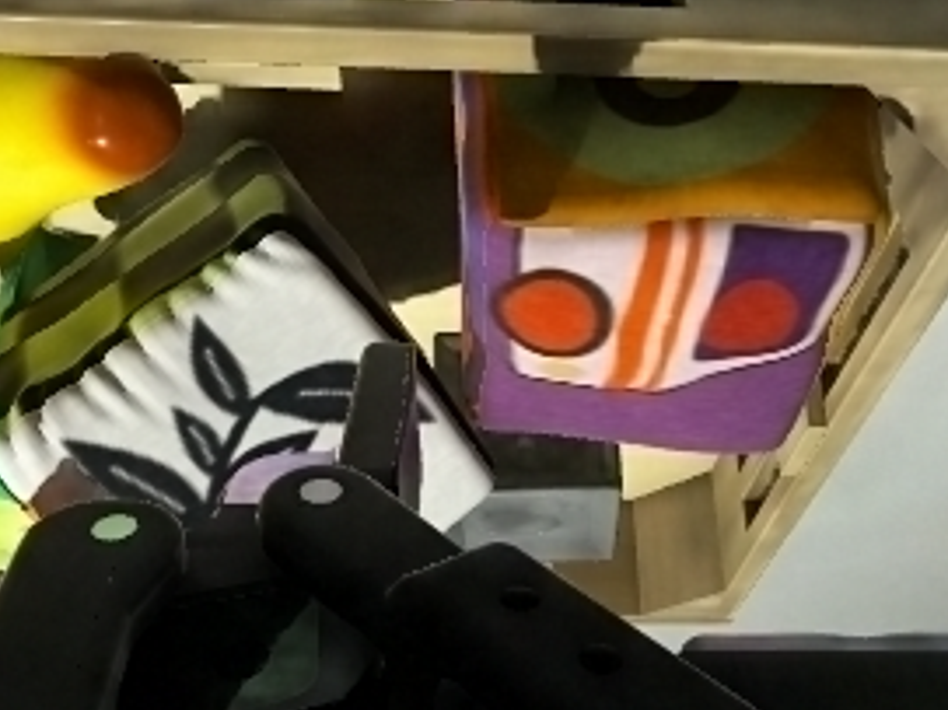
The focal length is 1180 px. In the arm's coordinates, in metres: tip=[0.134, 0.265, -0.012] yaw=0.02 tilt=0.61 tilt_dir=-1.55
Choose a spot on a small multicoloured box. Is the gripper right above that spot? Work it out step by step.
Small multicoloured box: pixel (624, 260)
Spot straight below the gripper: (670, 126)
Error right in the image ≈ -0.008 m
Error up in the image ≈ -0.010 m
Image right, in the arm's axes = (cos(yaw), sin(yaw)) = (cos(0.02), sin(0.02)) = (1.000, 0.020)
Image up, in the arm's axes = (-sin(yaw), cos(yaw)) = (-0.020, 1.000)
Move = error right × image right + error up × image up = -0.008 × (1.000, 0.020) + (-0.010) × (-0.020, 1.000) = (-0.008, -0.010) m
Target = tip + move = (0.134, 0.265) + (-0.008, -0.010) = (0.126, 0.255) m
Distance to move = √((-0.008)² + (-0.010)²) = 0.013 m
Lined up (within 0.02 m)? 0.013 < 0.02, so yes
